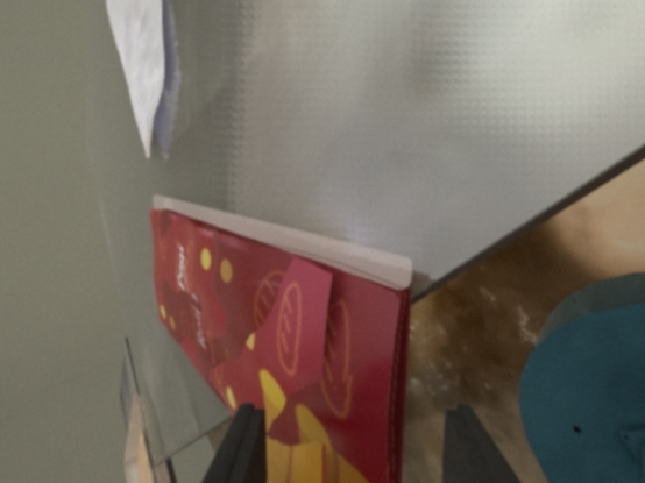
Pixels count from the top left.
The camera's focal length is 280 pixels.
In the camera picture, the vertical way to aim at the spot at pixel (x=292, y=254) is up.
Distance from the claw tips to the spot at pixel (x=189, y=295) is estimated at 6 in.
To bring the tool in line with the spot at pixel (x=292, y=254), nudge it left.
